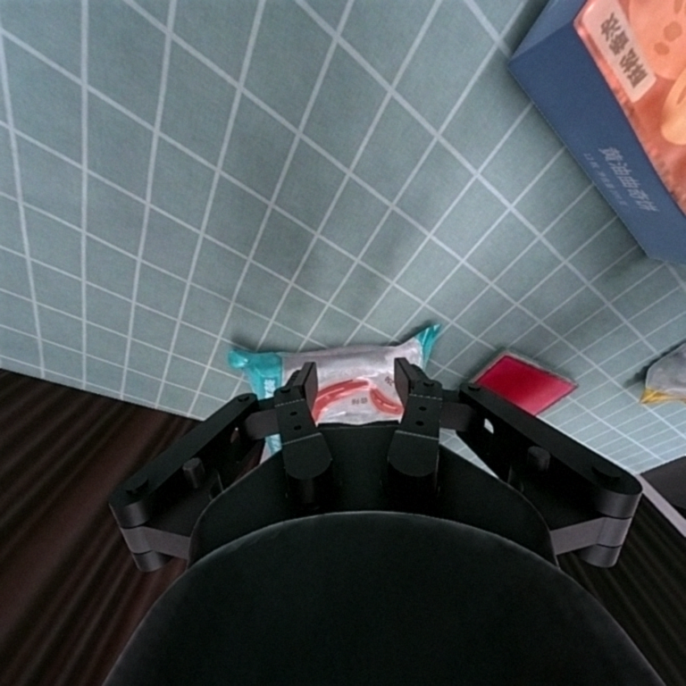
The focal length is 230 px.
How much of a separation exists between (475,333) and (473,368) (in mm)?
50

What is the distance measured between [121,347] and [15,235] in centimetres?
11.1

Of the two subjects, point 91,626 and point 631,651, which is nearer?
point 631,651

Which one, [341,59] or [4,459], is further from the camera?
[4,459]

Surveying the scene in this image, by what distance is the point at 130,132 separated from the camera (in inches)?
5.87

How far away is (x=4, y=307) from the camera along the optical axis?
0.217m

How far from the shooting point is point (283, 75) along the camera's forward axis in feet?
0.446

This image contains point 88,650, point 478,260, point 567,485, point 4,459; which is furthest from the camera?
point 4,459

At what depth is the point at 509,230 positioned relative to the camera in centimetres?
18.7

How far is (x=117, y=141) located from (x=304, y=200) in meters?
0.122

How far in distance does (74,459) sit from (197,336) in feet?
1.345

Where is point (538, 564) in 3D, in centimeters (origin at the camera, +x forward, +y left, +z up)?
(2.7, -2.2, -2.5)

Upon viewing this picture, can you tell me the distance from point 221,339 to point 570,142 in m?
0.312

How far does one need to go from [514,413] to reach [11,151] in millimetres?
325

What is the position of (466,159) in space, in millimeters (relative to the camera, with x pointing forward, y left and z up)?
(160, -85, 125)

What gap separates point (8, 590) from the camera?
0.286m

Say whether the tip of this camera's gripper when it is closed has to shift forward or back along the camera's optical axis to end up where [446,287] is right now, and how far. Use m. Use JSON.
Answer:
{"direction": "forward", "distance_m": 0.058}

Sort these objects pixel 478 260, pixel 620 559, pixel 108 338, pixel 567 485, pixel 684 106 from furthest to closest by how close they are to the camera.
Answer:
pixel 620 559 > pixel 108 338 > pixel 478 260 > pixel 684 106 > pixel 567 485

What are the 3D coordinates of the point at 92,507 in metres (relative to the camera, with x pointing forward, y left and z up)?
(0.362, 0.387, -0.254)

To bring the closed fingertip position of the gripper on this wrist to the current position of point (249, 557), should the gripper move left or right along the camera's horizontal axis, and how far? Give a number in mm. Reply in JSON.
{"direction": "left", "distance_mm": 19}

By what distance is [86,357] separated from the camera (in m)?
0.253

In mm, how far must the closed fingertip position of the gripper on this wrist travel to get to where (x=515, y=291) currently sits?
178

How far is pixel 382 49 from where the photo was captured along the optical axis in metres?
0.131

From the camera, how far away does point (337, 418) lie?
237 millimetres

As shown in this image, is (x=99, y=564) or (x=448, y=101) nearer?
(x=448, y=101)

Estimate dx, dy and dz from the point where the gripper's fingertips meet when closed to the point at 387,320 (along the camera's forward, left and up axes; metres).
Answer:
(0.077, -0.036, 0.044)

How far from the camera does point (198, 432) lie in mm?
87
